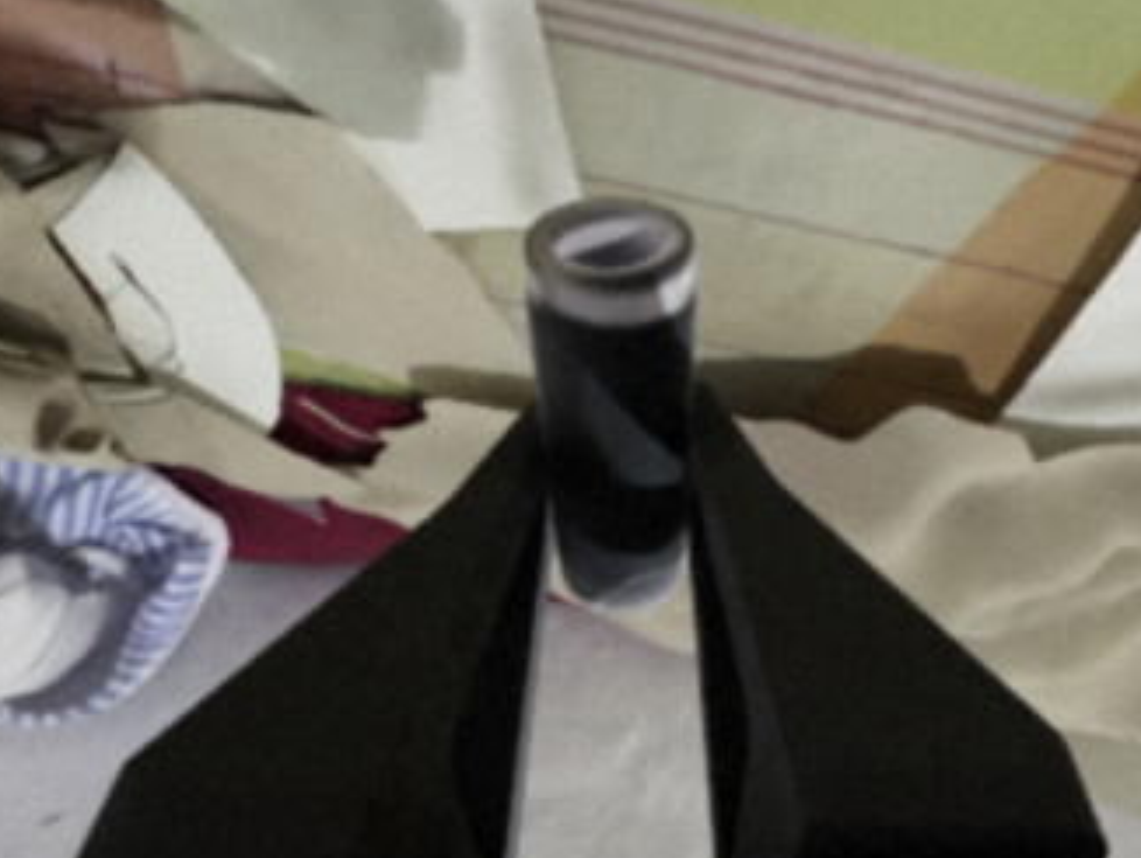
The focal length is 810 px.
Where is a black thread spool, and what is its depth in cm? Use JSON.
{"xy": [642, 271], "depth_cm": 9.2}
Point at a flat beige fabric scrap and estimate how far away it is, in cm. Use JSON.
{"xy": [379, 278], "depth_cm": 22.3}
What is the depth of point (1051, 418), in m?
0.239
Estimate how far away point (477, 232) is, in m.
0.204
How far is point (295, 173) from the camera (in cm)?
18.9
